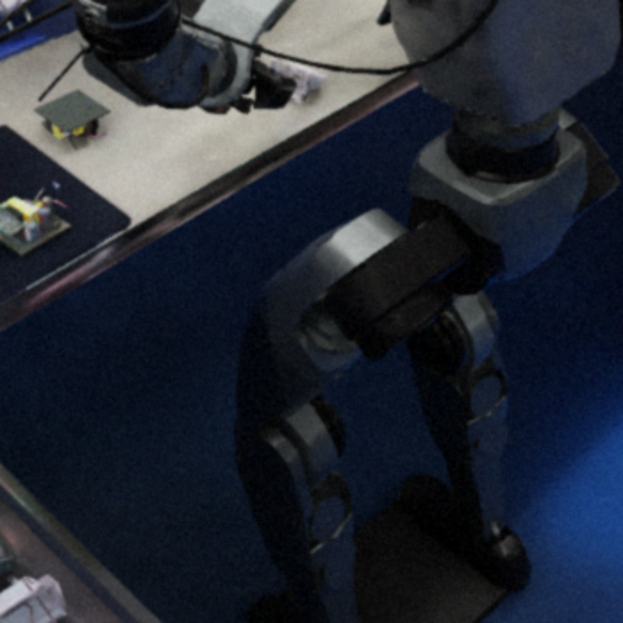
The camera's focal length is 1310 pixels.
**Has point (x=249, y=359) got more than 6 ft of space between it and the camera?**
no

**From point (x=498, y=559), how far is point (x=190, y=125)? (in feet)**
2.5 ft

**What's the z-distance of point (x=472, y=616) from the camera? (in feet)**
5.2 ft

**Seen from the camera, which is farther off, point (x=498, y=559) or point (x=190, y=125)?**
point (x=498, y=559)

**Roughly how far is point (x=472, y=616) from point (x=179, y=91) in the actual scene? (in feet)**
3.1 ft

**Could you work out the distance between point (x=249, y=359) and point (x=306, y=4)? (in feet)**
1.1 ft

